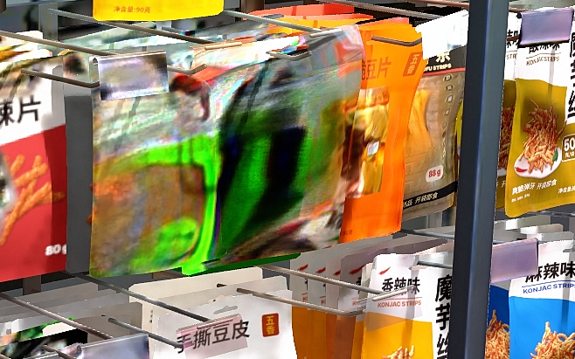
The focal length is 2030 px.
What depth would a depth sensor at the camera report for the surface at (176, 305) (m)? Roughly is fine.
2.3 metres.

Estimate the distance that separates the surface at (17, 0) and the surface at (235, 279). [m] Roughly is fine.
0.4 metres.

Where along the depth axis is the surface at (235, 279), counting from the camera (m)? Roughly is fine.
2.4 metres.

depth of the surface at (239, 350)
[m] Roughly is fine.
2.4 metres.

